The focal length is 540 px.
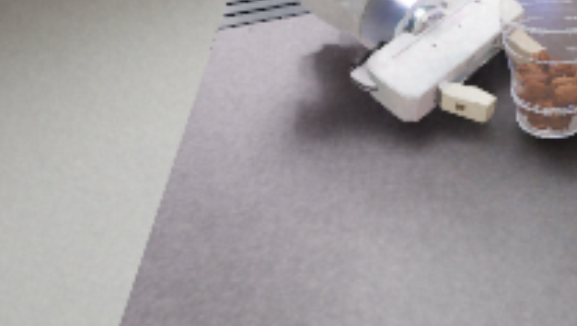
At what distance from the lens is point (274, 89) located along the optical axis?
2.125ft

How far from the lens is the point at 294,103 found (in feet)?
2.016

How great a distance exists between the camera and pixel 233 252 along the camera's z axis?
468 mm

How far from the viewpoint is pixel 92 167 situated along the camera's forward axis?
2078 millimetres

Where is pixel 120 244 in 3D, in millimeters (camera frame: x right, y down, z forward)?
(-445, 219, 1730)

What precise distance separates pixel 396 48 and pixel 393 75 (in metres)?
0.041

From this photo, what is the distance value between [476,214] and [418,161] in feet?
0.277

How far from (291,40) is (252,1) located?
0.639ft

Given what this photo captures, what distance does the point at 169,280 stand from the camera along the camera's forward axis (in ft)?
1.529

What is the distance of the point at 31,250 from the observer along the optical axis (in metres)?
1.820

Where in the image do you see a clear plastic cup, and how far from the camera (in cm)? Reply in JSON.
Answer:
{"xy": [572, 17], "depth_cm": 44.0}

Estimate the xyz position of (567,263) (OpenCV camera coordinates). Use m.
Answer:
(0.200, 0.073, 0.362)

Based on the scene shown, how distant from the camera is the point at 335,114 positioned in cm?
57.8

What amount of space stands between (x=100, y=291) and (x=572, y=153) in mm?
1408

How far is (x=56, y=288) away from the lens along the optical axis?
5.466 feet
